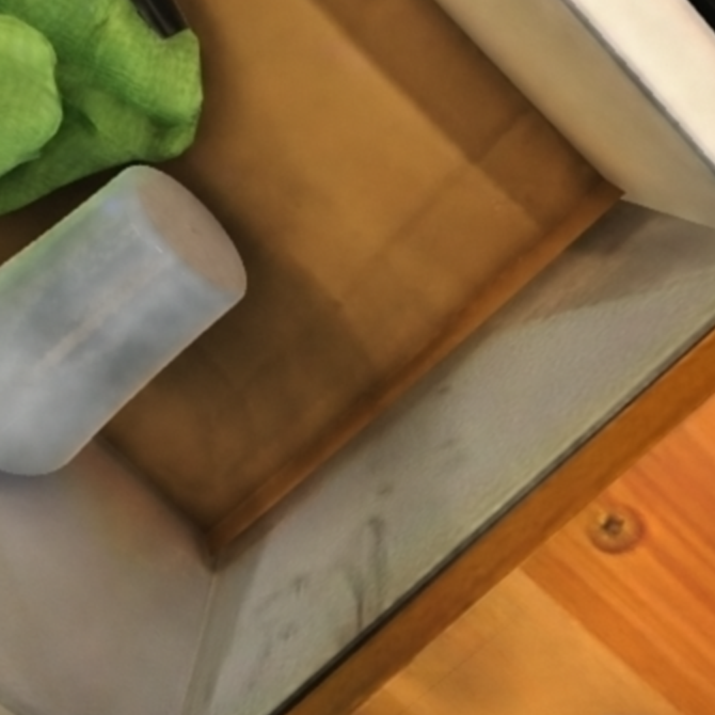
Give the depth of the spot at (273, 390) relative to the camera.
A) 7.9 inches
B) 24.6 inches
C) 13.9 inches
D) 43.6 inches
A
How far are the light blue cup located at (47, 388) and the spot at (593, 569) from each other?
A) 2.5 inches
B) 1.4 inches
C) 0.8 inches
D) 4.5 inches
D
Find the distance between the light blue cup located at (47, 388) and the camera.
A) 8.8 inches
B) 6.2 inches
B
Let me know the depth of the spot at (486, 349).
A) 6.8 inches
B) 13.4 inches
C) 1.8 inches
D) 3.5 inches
A
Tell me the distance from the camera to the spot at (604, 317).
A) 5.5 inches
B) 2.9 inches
A
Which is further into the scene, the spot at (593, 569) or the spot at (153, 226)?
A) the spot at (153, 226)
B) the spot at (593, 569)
A
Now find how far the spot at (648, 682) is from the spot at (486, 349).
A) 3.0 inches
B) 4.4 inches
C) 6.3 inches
A
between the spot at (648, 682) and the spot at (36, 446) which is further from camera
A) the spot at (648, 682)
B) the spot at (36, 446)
B
